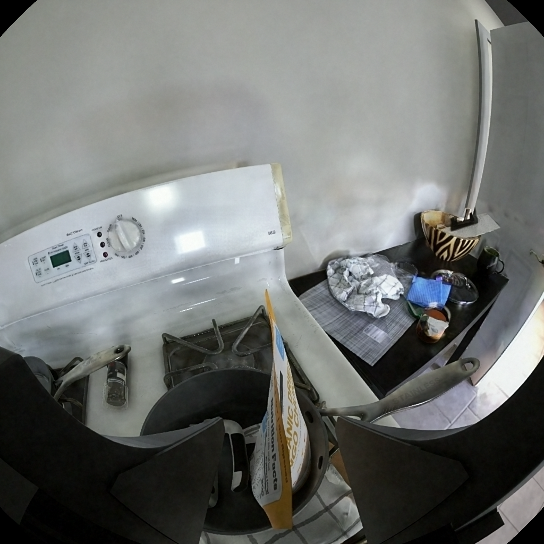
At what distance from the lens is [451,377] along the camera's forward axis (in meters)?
0.17

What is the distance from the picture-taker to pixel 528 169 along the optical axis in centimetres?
65.0

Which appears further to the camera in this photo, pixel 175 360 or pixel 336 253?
pixel 336 253

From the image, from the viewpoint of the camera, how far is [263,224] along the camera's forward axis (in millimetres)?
440

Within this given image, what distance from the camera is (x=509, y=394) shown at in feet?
3.03

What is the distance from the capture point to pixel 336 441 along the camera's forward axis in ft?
0.94

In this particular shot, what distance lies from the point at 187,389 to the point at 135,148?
20.87 inches

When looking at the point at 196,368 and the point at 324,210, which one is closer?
the point at 196,368

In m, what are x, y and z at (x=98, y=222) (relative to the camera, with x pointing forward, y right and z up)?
(0.334, -0.288, 0.082)

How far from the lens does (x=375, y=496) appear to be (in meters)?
0.06

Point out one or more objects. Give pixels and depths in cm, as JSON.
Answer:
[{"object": "grate", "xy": [261, 307], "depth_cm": 45.9}, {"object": "checked cloth", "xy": [360, 279], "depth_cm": 77.6}, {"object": "dark frying pan", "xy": [103, 359], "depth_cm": 25.7}, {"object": "small lid", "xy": [467, 290], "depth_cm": 69.9}, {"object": "brush", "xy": [242, 474], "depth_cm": 17.5}, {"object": "mango pack", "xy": [288, 442], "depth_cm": 11.9}]

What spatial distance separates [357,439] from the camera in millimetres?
79

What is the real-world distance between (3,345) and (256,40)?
0.97 meters

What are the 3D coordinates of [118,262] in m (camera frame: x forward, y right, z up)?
(0.362, -0.259, 0.017)

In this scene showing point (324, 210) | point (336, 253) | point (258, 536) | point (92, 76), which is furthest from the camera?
point (336, 253)

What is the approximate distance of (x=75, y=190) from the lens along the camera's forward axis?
44.5 centimetres

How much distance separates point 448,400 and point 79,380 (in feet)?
5.42

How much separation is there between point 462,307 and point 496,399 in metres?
1.03
